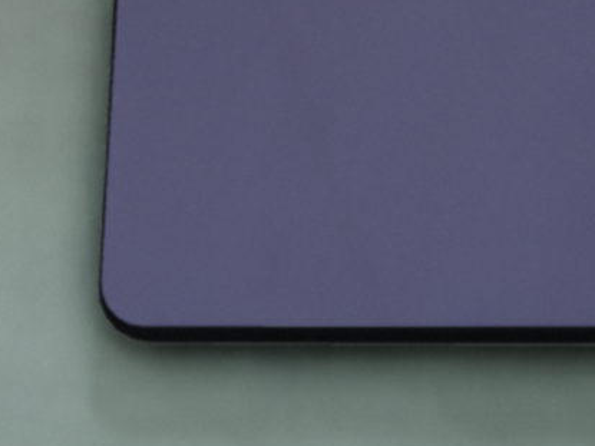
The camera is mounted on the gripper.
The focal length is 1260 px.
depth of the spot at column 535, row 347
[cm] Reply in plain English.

The distance from the camera to the spot at column 535, row 347 is 20.7 cm.

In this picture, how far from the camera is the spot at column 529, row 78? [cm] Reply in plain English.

Along the camera's viewing axis, the spot at column 529, row 78 is 20.3 cm out.

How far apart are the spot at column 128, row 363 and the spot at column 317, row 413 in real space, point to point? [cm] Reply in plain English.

distance from the spot at column 128, row 363 to the spot at column 317, row 413 is roughly 3.3 cm

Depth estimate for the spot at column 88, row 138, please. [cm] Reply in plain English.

Measured from the camera, the spot at column 88, row 138 is 21.7 cm away.

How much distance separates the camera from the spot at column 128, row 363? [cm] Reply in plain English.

The distance between the lens and the spot at column 128, row 363 is 21.1 cm.

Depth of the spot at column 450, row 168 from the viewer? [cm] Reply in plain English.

From the lens, the spot at column 450, row 168 is about 20.2 cm away.

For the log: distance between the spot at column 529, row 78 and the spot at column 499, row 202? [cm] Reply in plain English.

The spot at column 529, row 78 and the spot at column 499, row 202 are 2.1 cm apart.

